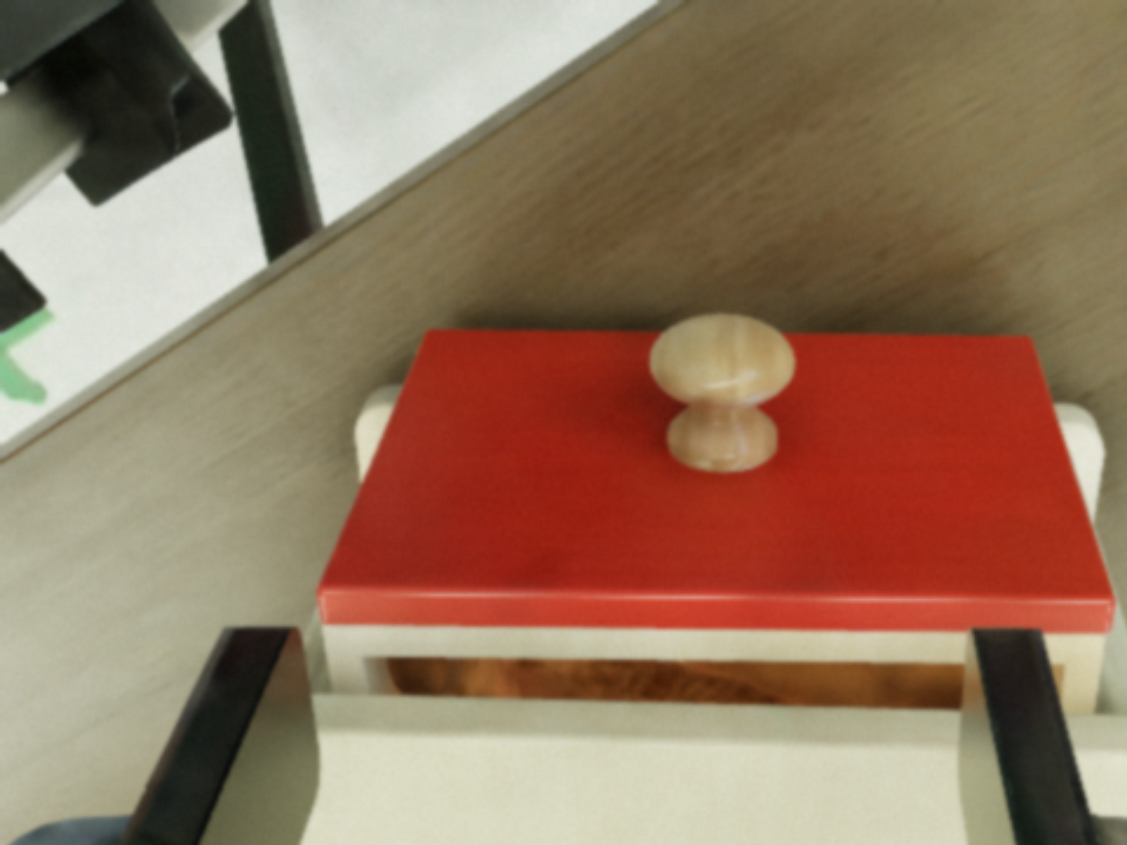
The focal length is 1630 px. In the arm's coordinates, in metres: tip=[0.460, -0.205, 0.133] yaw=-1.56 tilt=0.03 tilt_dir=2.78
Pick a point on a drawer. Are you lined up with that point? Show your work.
Drawer: pixel (487, 545)
Spot straight below the gripper: (694, 185)
Offset right in the picture ~ -0.028 m
Offset up in the picture ~ -0.024 m
Picture right, in the arm's axes = (cos(yaw), sin(yaw)) = (cos(-1.56), sin(-1.56)) = (0.011, -1.000)
Picture up, in the arm's axes = (-sin(yaw), cos(yaw)) = (1.000, 0.011)
Move = offset right * picture right + offset up * picture up = -0.028 * (0.011, -1.000) + (-0.024) * (1.000, 0.011) = (-0.024, 0.028) m
Target = tip + move = (0.460, -0.205) + (-0.024, 0.028) = (0.436, -0.177) m
Length of the move = sqrt((-0.024)**2 + 0.028**2) = 0.037 m
Lined up (within 0.02 m)? 0.037 >= 0.02, so no
